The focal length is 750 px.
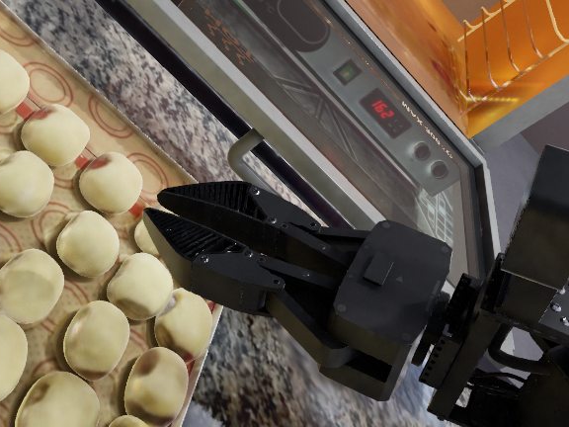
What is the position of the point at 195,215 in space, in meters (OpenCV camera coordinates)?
(-0.053, 0.001, 0.451)

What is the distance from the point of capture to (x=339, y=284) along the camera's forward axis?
1.337ft

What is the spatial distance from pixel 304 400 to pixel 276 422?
0.159 feet

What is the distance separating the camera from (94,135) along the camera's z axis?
622 mm

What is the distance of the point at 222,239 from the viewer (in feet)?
1.376

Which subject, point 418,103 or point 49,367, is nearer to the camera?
point 49,367

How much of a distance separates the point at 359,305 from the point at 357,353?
0.033m

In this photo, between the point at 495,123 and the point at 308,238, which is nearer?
the point at 308,238

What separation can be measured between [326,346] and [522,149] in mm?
1415

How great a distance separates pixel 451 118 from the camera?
1.035 m

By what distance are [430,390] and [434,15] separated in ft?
2.231

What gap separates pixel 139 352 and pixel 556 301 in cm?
30.1

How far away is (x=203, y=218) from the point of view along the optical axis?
45.0cm

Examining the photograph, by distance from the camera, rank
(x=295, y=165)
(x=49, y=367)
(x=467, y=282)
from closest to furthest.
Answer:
(x=467, y=282) → (x=49, y=367) → (x=295, y=165)

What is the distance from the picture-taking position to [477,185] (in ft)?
3.289

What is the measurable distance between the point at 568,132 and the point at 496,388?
1.451 metres

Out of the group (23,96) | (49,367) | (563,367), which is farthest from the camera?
(23,96)

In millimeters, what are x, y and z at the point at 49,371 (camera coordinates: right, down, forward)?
(-149, 100, 478)

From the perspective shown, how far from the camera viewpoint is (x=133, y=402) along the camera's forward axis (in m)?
0.494

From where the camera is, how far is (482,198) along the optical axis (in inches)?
38.22

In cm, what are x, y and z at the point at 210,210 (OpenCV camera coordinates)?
(-4.3, -0.2, 44.3)

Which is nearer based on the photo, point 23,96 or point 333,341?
point 333,341

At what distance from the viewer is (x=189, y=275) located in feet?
1.361
